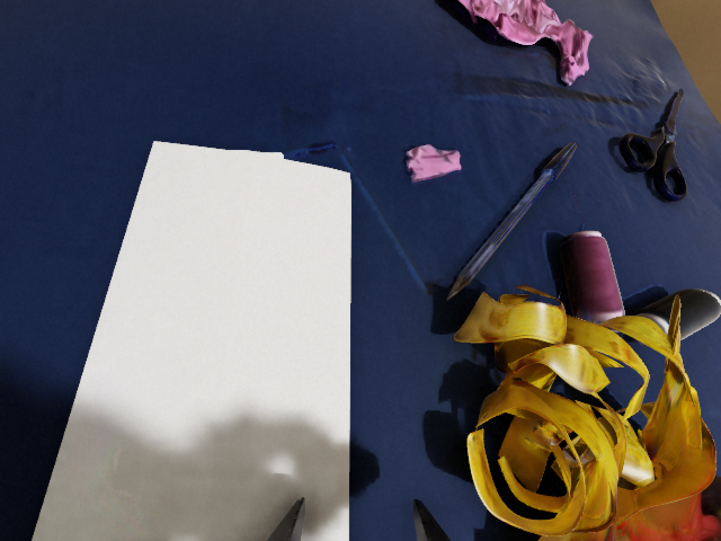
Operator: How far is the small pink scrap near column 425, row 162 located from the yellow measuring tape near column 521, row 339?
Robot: 11.7cm.
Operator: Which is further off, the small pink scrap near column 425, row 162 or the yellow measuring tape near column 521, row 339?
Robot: The small pink scrap.
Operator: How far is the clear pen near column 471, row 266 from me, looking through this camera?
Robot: 15.7cm.
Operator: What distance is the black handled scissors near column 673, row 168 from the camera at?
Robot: 22.6cm.
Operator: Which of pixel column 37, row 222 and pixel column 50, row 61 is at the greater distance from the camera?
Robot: Pixel column 50, row 61.
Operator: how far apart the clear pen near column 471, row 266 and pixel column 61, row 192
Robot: 20.3cm.
